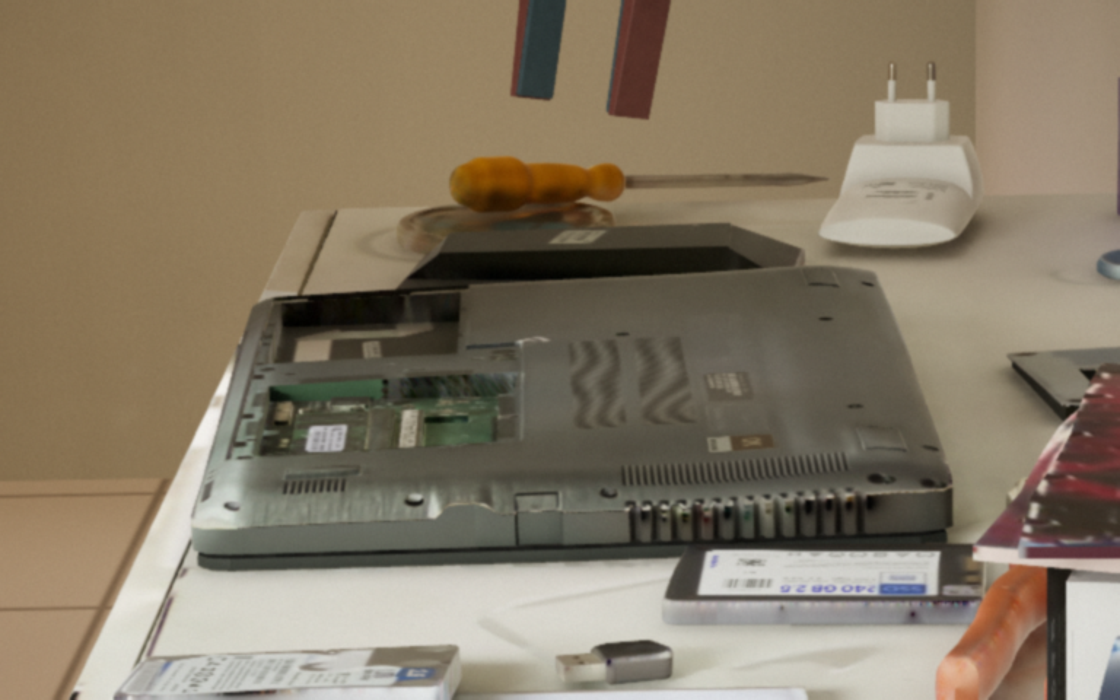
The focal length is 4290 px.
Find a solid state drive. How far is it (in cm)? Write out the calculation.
Position in the image: (815, 581)
Edges: (667, 584), (985, 584)
Size in the image = 985 - 667 = 318 px
Actual size ≈ 10.2 cm
Depth = focal length × actual size / size in the image = 4290 × 10.2 / 318 = 137.6 cm
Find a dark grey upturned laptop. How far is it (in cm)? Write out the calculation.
Position in the image: (643, 379)
Edges: (213, 441), (925, 401)
Size in the image = √((925 - 213)² + (441 - 401)²) = 713 px
Actual size ≈ 25.6 cm
Depth = focal length × actual size / size in the image = 4290 × 25.6 / 713 = 154.0 cm
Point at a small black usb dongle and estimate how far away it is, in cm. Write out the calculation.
Position in the image: (638, 658)
Edges: (555, 669), (673, 657)
Size in the image = √((673 - 555)² + (669 - 657)²) = 119 px
Actual size ≈ 3.6 cm
Depth = focal length × actual size / size in the image = 4290 × 3.6 / 119 = 129.8 cm
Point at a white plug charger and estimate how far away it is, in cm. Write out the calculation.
Position in the image: (885, 201)
Edges: (856, 141), (984, 193)
Size in the image = √((984 - 856)² + (193 - 141)²) = 138 px
Actual size ≈ 6.4 cm
Depth = focal length × actual size / size in the image = 4290 × 6.4 / 138 = 199.0 cm
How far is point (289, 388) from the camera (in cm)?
162.4
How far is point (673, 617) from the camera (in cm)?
136.0
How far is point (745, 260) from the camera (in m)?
1.847
